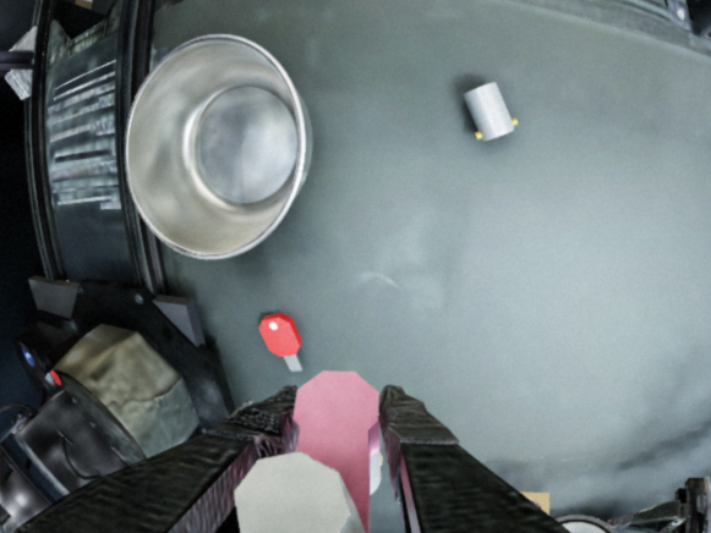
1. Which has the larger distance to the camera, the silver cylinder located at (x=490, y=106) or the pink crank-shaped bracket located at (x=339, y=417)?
The silver cylinder.
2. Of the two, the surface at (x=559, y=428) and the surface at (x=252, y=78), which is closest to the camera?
The surface at (x=252, y=78).
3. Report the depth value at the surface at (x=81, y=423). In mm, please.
179 mm.
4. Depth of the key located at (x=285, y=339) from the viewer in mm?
234 mm.
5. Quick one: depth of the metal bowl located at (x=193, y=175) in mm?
208 mm.
